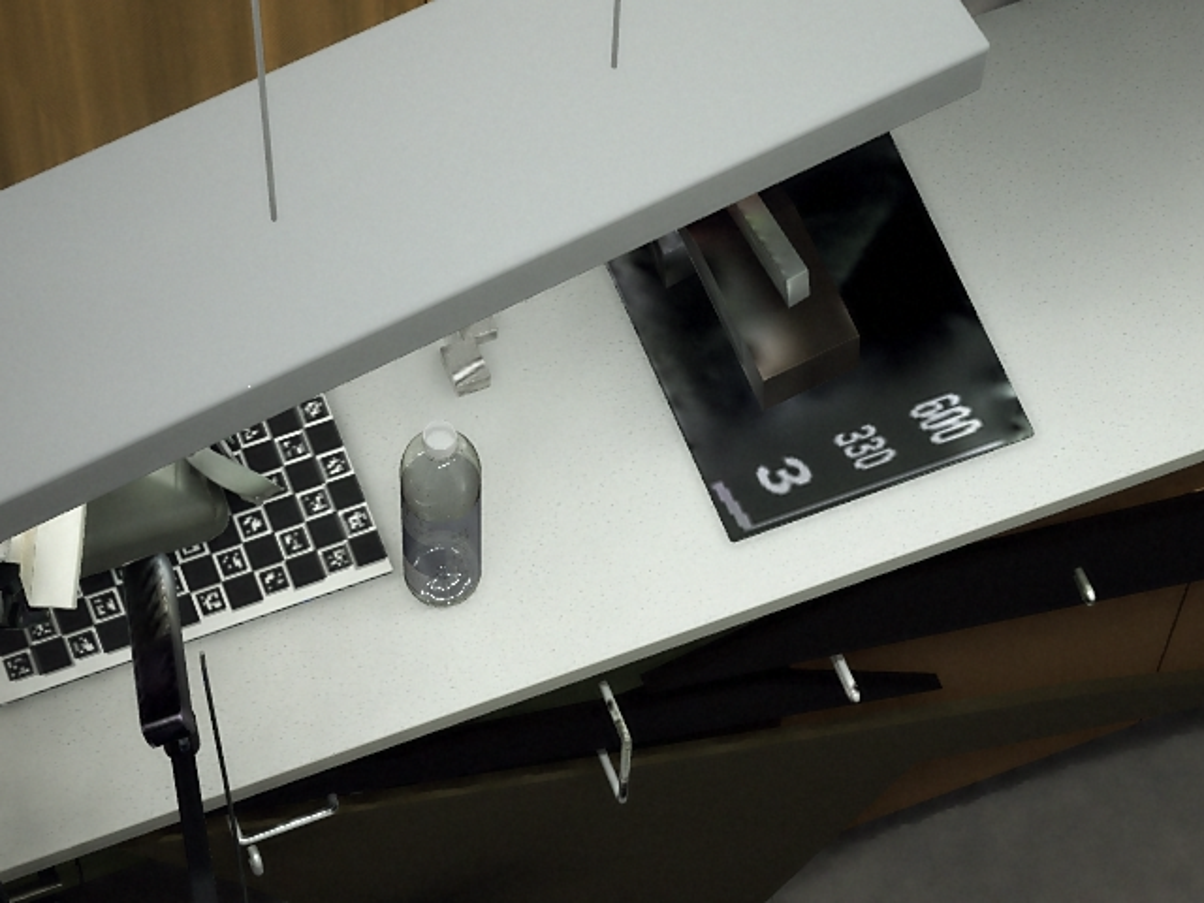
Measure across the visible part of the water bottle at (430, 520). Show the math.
Actual span ≈ 7.1 cm
Edges: (401, 520), (481, 520)
Span in pixels = 481 - 401 = 80 px
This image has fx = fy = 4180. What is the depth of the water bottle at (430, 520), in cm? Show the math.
Depth = focal length × actual span / span in pixels = 4180 × 7.1 / 80 = 371.0 cm
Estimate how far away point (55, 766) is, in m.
3.786
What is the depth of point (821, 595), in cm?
393.4
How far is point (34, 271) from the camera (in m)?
2.305
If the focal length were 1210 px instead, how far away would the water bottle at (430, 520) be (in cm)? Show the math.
Depth = focal length × actual span / span in pixels = 1210 × 7.1 / 80 = 107.4 cm
